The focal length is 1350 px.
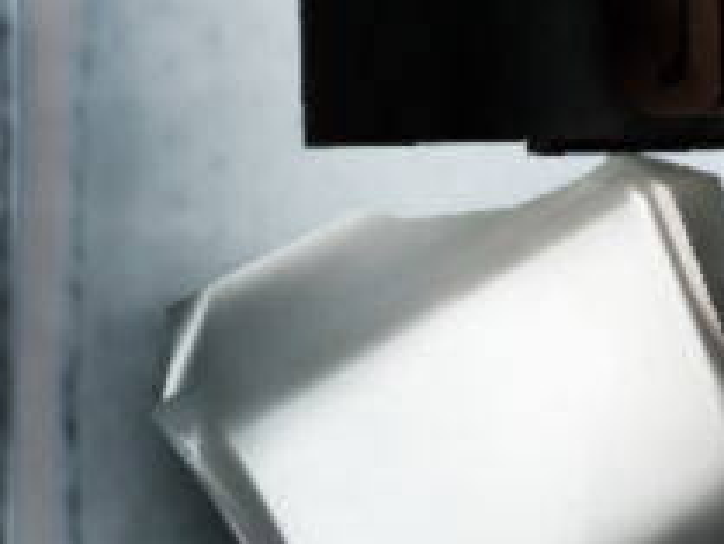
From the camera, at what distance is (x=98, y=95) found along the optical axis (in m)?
0.109

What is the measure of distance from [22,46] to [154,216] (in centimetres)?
1.9

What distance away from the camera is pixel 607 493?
0.385ft

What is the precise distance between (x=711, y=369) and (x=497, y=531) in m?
0.028

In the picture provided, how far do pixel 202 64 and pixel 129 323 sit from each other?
0.87 inches

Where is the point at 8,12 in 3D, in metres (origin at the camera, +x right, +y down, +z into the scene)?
(-0.030, -0.022, 0.113)

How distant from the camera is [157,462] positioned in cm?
10.8

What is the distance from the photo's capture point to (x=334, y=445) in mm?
105

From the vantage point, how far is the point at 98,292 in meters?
0.108

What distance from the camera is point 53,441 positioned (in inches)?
4.30

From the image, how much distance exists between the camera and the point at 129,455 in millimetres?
108

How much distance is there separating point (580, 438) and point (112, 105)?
4.8 centimetres

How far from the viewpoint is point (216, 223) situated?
0.109 metres

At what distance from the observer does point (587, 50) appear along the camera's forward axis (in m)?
0.047

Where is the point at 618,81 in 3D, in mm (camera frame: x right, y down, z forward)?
(9, -7, 49)

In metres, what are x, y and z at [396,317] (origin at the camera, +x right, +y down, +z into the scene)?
(0.003, 0.004, 0.111)
